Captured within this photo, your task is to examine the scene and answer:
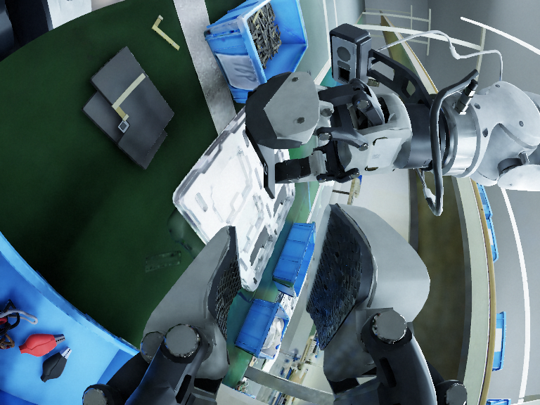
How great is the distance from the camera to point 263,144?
142mm

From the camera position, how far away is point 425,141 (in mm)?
146

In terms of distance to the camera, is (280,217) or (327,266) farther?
(280,217)

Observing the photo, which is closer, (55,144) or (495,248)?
(55,144)

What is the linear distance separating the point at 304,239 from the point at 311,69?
49.8 cm

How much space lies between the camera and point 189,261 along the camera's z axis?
275 millimetres

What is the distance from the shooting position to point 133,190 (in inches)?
7.22

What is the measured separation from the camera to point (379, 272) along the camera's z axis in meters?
0.045

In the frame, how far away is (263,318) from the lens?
1.525 ft

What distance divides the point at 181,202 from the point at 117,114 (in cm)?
11.3

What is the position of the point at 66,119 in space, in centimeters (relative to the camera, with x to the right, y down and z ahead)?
(-14.3, -5.8, 11.1)

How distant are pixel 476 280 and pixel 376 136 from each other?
0.290 m

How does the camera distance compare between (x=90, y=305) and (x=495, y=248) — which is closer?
(x=90, y=305)

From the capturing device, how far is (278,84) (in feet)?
0.495

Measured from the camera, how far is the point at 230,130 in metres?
0.291

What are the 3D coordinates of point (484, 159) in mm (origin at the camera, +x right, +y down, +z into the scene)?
(212, -43, 158)

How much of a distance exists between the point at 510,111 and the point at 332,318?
218mm
